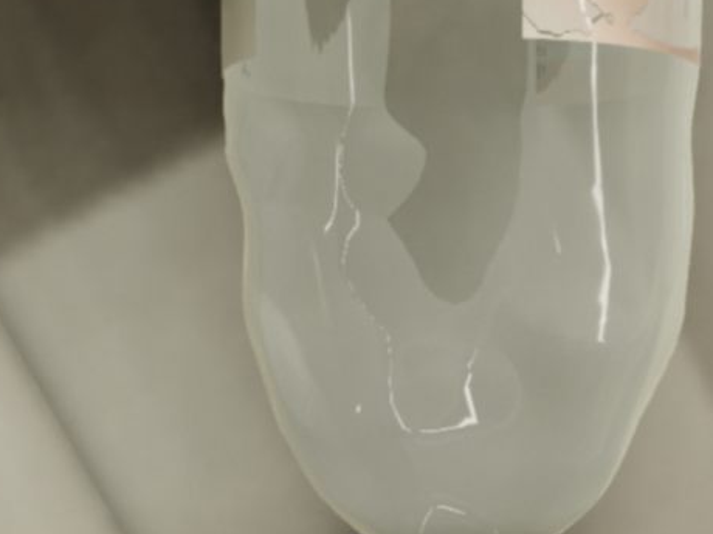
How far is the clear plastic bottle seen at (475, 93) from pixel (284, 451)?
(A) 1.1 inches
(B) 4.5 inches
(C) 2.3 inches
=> (B)
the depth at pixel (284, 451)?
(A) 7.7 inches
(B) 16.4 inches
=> (A)
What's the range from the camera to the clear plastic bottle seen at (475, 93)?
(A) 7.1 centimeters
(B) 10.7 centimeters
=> (B)
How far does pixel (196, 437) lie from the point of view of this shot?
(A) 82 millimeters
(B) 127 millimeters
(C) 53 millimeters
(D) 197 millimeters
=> (D)
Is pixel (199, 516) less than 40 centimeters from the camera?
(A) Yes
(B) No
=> (A)
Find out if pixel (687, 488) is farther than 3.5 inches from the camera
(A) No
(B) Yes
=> (B)
